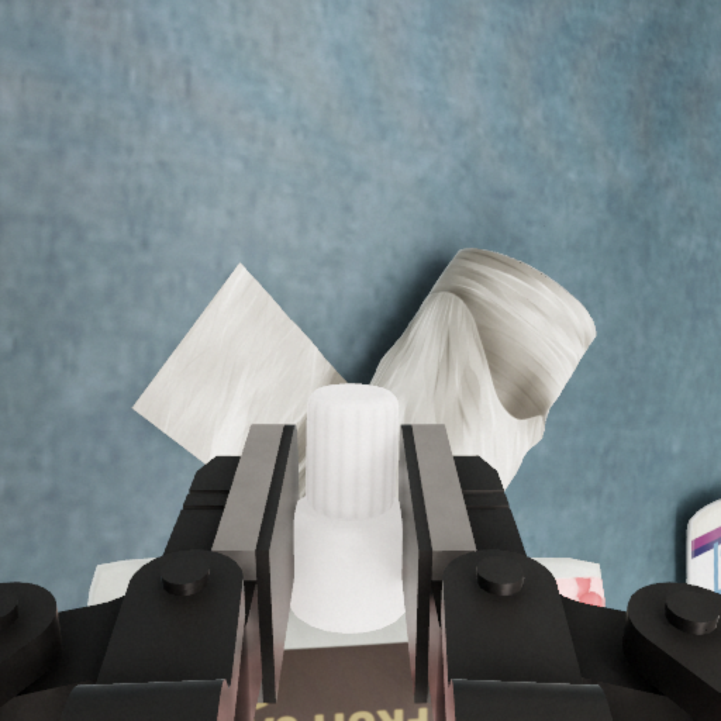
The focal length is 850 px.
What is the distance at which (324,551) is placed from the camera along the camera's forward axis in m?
0.123

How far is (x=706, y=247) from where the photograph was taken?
452 mm

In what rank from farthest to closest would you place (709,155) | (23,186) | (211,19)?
(709,155), (211,19), (23,186)

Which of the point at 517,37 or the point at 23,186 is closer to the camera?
the point at 23,186

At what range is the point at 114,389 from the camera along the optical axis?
308 millimetres

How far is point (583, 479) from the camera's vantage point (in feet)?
1.431

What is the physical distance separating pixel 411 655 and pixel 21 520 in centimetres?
23.0

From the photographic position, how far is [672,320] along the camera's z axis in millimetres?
449

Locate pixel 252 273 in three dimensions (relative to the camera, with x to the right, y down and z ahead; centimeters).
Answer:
(-4.1, -3.3, 32.6)

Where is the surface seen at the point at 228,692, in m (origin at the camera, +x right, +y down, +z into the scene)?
(-0.011, 0.029, 0.074)

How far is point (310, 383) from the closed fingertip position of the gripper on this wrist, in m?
0.218

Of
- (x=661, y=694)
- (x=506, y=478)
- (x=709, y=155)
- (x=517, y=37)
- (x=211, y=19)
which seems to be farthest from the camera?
(x=709, y=155)

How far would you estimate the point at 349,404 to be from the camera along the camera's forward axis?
4.79 inches

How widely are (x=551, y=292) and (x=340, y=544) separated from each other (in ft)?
0.721

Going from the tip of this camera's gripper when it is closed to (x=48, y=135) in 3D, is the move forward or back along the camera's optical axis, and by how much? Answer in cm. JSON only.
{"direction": "forward", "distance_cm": 15.4}

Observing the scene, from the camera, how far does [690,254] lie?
0.447 m

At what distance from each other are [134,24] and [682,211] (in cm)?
28.7

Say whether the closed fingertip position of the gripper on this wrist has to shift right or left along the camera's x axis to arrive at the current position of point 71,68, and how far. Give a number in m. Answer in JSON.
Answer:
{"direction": "left", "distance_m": 0.094}

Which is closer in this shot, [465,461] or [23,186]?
[465,461]

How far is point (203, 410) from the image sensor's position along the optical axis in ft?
1.063

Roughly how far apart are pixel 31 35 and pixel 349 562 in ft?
0.747

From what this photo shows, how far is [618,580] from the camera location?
463 millimetres

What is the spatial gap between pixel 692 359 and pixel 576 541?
11.8cm

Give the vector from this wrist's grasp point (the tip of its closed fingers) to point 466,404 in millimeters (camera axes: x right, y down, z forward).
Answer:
(41, -5, 185)

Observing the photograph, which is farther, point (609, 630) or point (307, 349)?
point (307, 349)

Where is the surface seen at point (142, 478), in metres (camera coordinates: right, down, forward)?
(-0.082, 0.044, 0.319)

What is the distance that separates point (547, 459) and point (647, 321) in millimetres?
91
